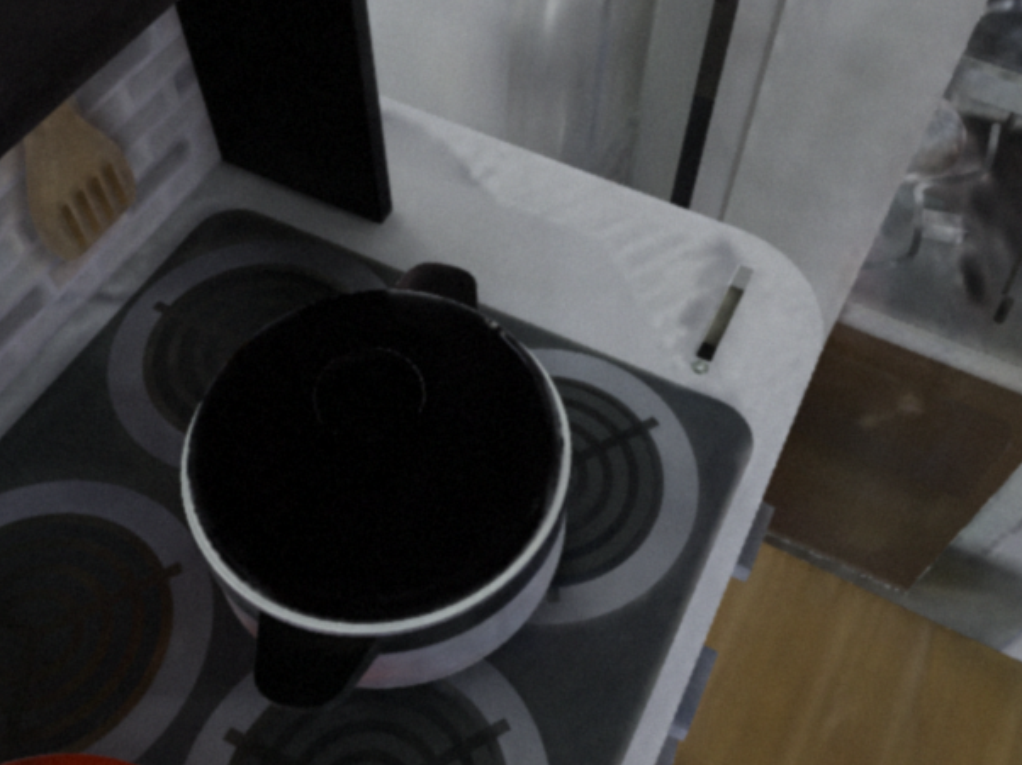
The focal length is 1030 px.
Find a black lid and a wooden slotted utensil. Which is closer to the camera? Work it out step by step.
Black lid: at (449, 426), depth ~ 31.1 cm
Wooden slotted utensil: at (73, 212), depth ~ 38.3 cm
Comparison: 31.1 < 38.3
Answer: black lid
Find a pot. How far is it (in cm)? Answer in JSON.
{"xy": [331, 669], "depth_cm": 29.0}
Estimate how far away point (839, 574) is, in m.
1.164
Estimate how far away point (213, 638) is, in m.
0.349
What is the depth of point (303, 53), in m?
0.393
